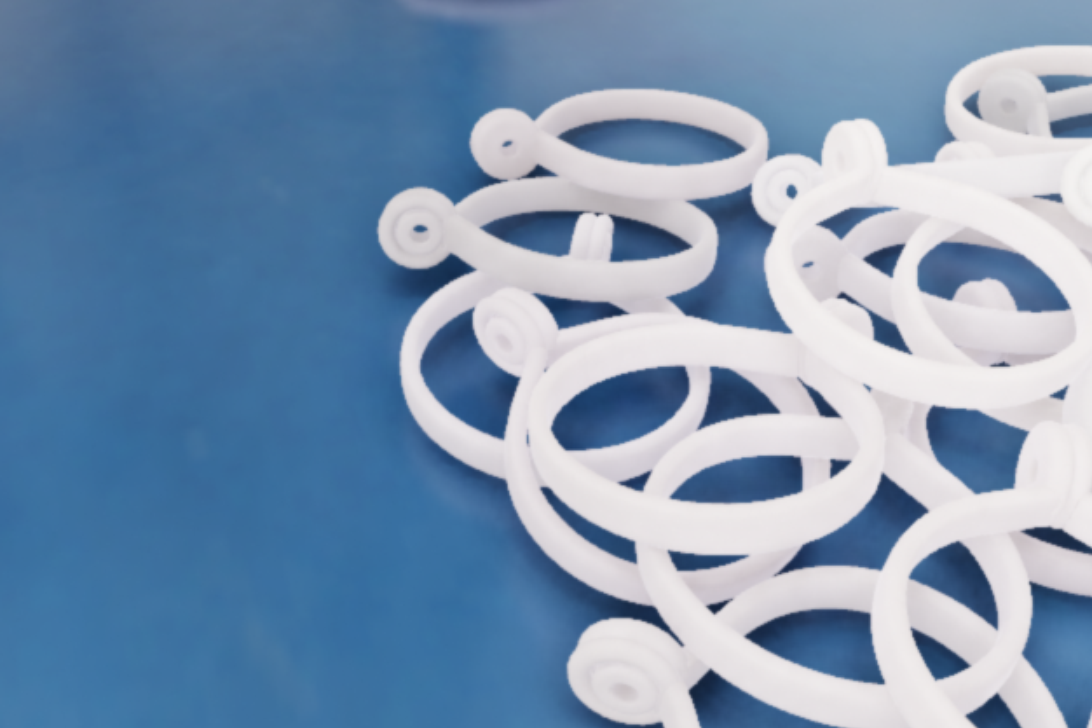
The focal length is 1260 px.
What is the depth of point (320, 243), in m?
0.221
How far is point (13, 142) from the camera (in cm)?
25.0
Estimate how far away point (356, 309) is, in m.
0.205
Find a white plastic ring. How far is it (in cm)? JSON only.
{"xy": [569, 280], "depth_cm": 18.6}
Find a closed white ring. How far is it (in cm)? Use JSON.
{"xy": [846, 177], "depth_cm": 18.2}
